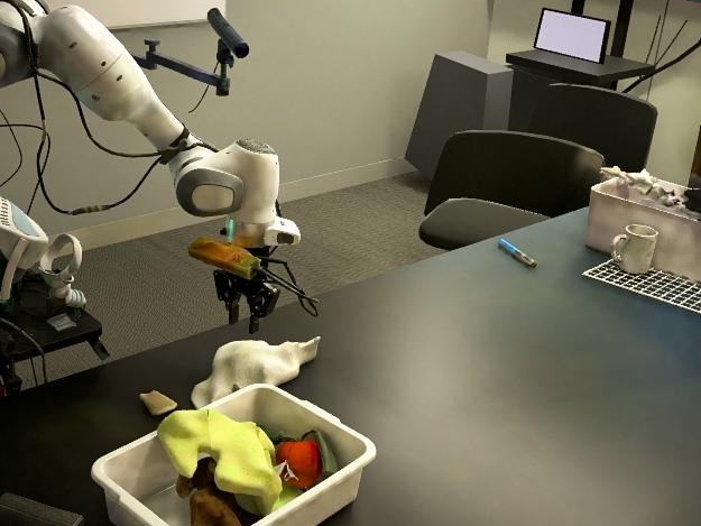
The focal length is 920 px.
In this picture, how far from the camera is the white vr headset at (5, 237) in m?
approximately 1.65 m
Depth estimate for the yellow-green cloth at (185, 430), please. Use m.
approximately 1.36 m
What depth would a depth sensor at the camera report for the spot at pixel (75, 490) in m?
approximately 1.42 m
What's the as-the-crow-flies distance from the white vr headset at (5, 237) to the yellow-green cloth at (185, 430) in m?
approximately 0.56 m
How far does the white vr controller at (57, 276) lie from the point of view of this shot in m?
approximately 1.73 m
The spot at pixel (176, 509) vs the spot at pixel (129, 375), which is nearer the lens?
the spot at pixel (176, 509)
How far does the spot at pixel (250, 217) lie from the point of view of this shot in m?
approximately 1.59 m
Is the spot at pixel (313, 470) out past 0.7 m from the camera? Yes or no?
yes
